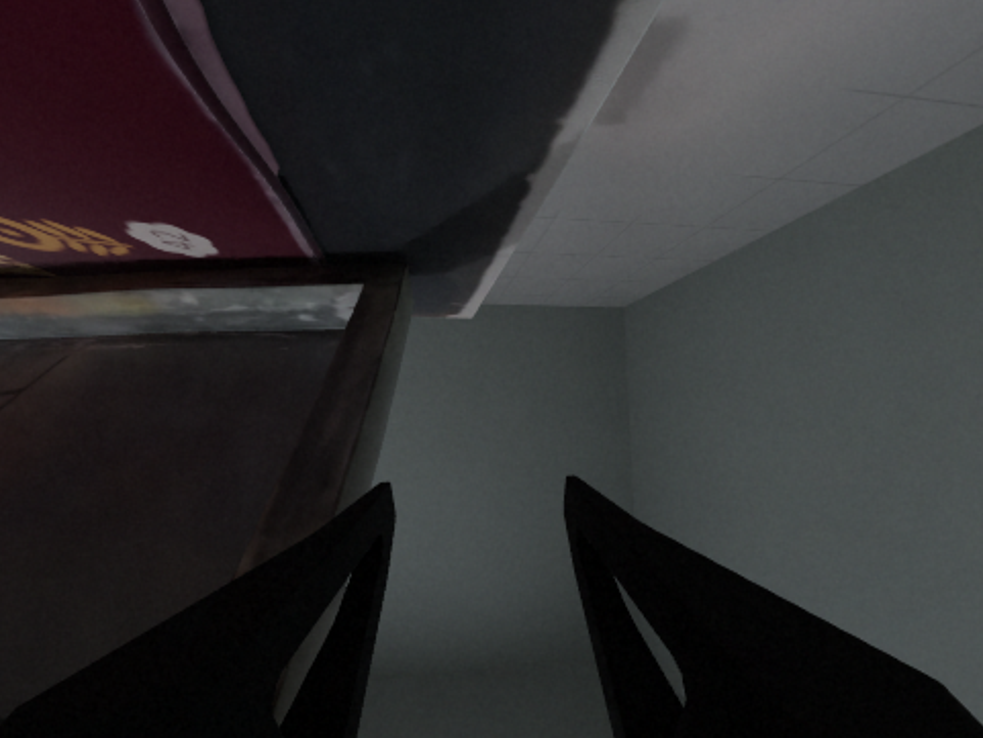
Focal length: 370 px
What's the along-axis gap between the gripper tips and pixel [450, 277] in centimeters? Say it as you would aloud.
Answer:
twenty-six centimetres
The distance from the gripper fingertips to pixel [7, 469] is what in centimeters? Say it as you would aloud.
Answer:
thirty centimetres
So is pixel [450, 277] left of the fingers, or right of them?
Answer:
left
